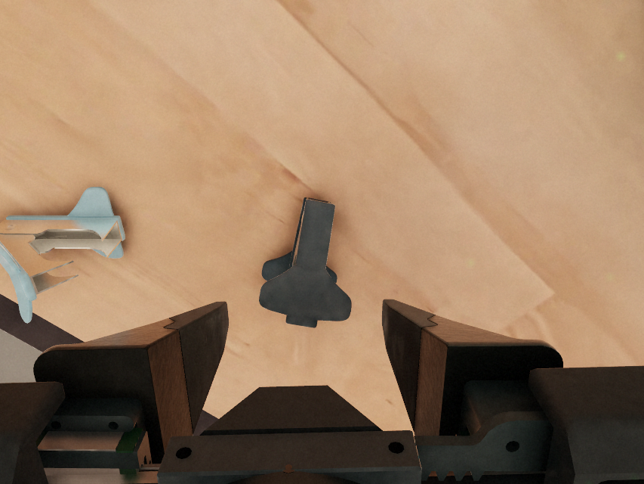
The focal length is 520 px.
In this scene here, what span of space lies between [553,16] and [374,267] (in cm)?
12.7

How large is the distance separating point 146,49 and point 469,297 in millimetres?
185

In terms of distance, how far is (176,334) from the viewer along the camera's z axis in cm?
14.4

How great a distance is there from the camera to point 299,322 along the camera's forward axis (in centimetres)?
20.5

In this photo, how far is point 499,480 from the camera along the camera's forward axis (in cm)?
11.9

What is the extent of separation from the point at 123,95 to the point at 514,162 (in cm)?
16.4

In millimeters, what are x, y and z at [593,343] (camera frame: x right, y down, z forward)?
(144, 54, 278)

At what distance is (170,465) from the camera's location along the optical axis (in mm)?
95

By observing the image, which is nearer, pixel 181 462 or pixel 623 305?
pixel 181 462

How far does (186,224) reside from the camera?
23.7 cm

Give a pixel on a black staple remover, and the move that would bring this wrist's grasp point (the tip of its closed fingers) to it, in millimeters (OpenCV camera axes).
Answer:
(317, 290), offset (4, -7, 7)

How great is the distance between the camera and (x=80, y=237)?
0.232 meters

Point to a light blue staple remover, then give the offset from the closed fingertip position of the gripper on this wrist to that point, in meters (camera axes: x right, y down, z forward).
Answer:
(87, 228), offset (-0.095, -0.032, 0.021)

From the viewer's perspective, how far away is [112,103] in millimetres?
207

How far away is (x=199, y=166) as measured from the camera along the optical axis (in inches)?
8.75

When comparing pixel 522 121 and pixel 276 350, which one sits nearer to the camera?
pixel 522 121

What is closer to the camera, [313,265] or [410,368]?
[410,368]

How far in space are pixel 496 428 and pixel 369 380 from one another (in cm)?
18.2

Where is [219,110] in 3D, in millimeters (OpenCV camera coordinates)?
(-42, -53, 210)
